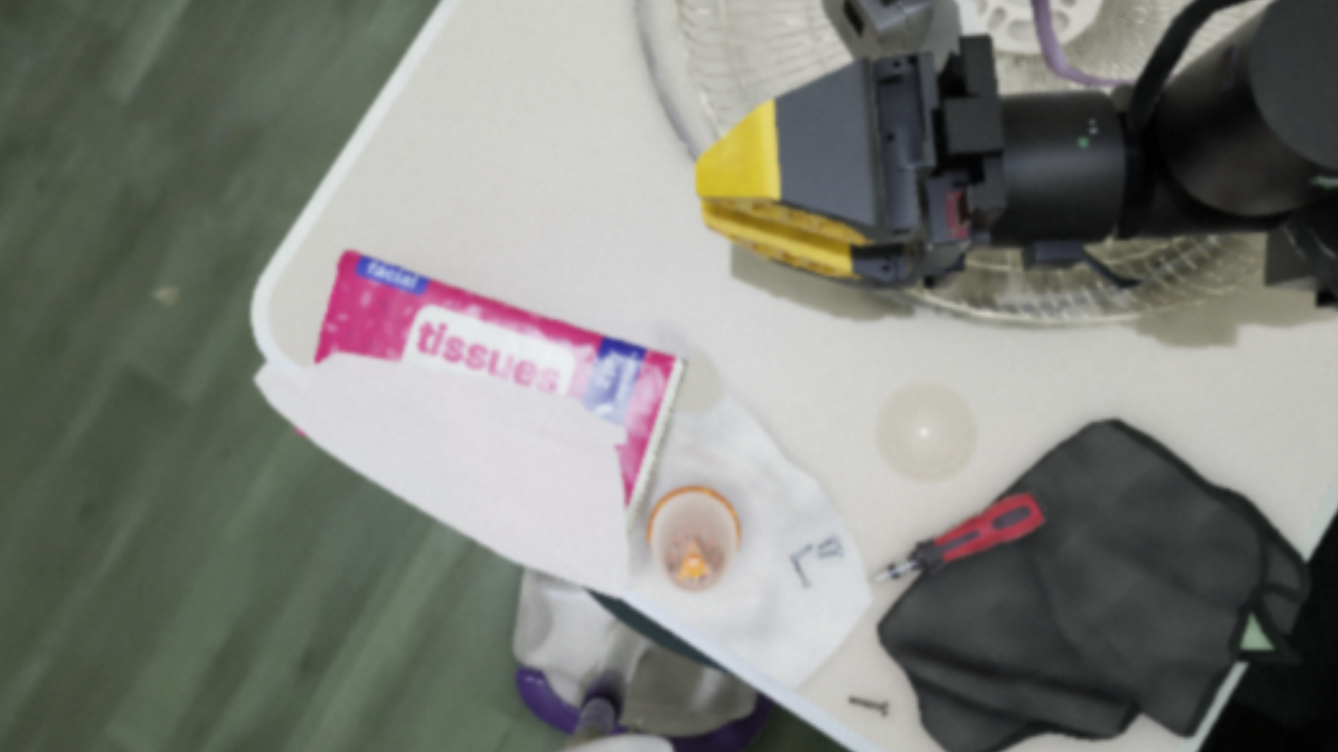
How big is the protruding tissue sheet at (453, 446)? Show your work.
Real span ≈ 20.1 cm
Edge pixels: (256, 374), (623, 508)
Apparent span = √((623 − 256)² + (508 − 374)²) = 391 px
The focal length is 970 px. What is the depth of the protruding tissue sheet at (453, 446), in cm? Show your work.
Distance from the camera = focal length × real span ÷ apparent span = 970 × 20.1 ÷ 391 = 49.9 cm
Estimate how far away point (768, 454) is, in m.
0.579
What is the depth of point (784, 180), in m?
0.322
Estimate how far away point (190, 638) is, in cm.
113.5
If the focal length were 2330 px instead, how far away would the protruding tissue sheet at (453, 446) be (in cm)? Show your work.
Distance from the camera = focal length × real span ÷ apparent span = 2330 × 20.1 ÷ 391 = 119.8 cm
